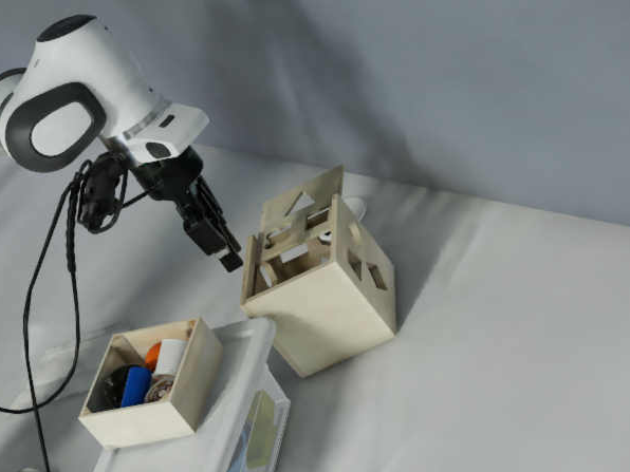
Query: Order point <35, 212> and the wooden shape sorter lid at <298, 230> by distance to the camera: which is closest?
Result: the wooden shape sorter lid at <298, 230>
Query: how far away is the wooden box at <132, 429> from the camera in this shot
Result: 5.5 ft
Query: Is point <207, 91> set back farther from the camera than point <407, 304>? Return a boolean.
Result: true
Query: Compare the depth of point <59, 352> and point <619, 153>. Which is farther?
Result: point <59, 352>
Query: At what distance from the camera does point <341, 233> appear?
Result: 5.8 ft
